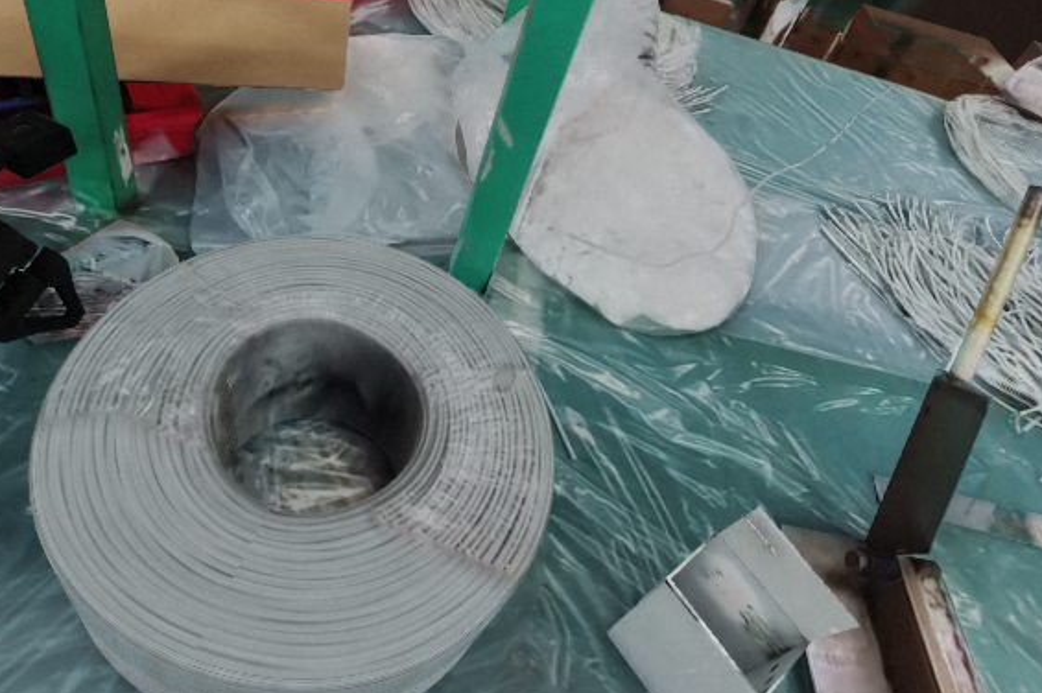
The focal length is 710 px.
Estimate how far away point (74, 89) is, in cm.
57.1
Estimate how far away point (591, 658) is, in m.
0.514
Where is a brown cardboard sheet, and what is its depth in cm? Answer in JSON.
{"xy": [235, 35], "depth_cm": 75.0}
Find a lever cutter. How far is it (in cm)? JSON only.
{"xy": [880, 671], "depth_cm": 55.5}
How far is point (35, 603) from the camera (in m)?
0.453
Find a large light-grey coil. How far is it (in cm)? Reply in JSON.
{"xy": [111, 533], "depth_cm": 36.8}
